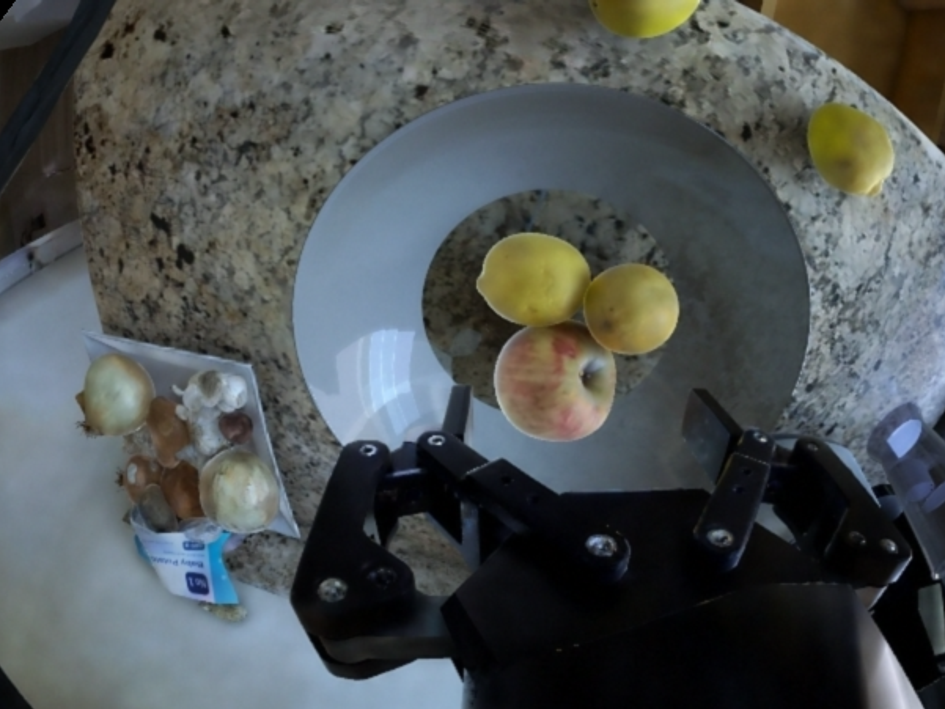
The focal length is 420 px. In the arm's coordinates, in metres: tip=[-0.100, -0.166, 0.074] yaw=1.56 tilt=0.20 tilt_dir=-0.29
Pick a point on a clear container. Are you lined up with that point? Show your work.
Clear container: pixel (936, 508)
Where the gripper would land: (566, 308)
Gap right in the picture ≈ 0.386 m
Gap up in the picture ≈ -0.128 m
Picture right, in the arm's axes = (cos(yaw), sin(yaw)) = (cos(1.56), sin(1.56)) = (0.011, 1.000)
Picture up, in the arm's axes = (-sin(yaw), cos(yaw)) = (-1.000, 0.011)
Move = gap right * picture right + gap up * picture up = 0.386 * (0.011, 1.000) + (-0.128) * (-1.000, 0.011) = (0.132, 0.385) m
Target = tip + move = (-0.100, -0.166) + (0.132, 0.385) = (0.032, 0.219) m
Distance to move = sqrt(0.132^2 + 0.385^2) = 0.407 m
Lined up (within 0.02 m)? 0.407 >= 0.02, so no
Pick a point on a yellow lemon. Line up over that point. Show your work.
Yellow lemon: pixel (849, 167)
Where the gripper would land: (566, 308)
Gap right in the picture ≈ 0.172 m
Gap up in the picture ≈ 0.114 m
Picture right, in the arm's axes = (cos(yaw), sin(yaw)) = (cos(1.56), sin(1.56)) = (0.011, 1.000)
Picture up, in the arm's axes = (-sin(yaw), cos(yaw)) = (-1.000, 0.011)
Move = gap right * picture right + gap up * picture up = 0.172 * (0.011, 1.000) + 0.114 * (-1.000, 0.011) = (-0.112, 0.173) m
Target = tip + move = (-0.100, -0.166) + (-0.112, 0.173) = (-0.212, 0.007) m
Distance to move = sqrt((-0.112)^2 + 0.173^2) = 0.206 m
Already lined up (within 0.02 m)? 0.206 >= 0.02, so no
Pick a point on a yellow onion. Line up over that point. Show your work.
Yellow onion: pixel (113, 393)
Where the gripper would land: (566, 308)
Gap right in the picture ≈ -0.415 m
Gap up in the picture ≈ -0.079 m
Picture right, in the arm's axes = (cos(yaw), sin(yaw)) = (cos(1.56), sin(1.56)) = (0.011, 1.000)
Picture up, in the arm's axes = (-sin(yaw), cos(yaw)) = (-1.000, 0.011)
Move = gap right * picture right + gap up * picture up = -0.415 * (0.011, 1.000) + (-0.079) * (-1.000, 0.011) = (0.074, -0.416) m
Target = tip + move = (-0.100, -0.166) + (0.074, -0.416) = (-0.026, -0.582) m
Distance to move = sqrt(0.074^2 + (-0.416)^2) = 0.423 m
Already lined up (within 0.02 m)? 0.423 >= 0.02, so no
